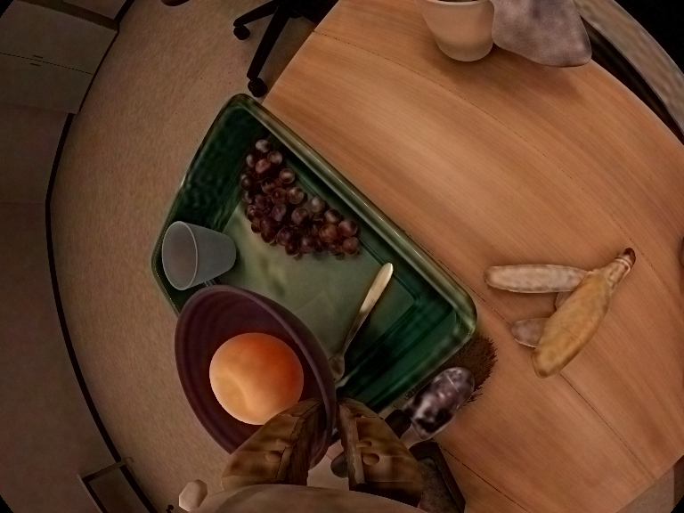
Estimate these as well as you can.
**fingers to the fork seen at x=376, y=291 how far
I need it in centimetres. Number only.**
13.2

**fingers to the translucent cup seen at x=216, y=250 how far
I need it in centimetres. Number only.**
23.2

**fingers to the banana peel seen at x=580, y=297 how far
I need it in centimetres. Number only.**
21.4

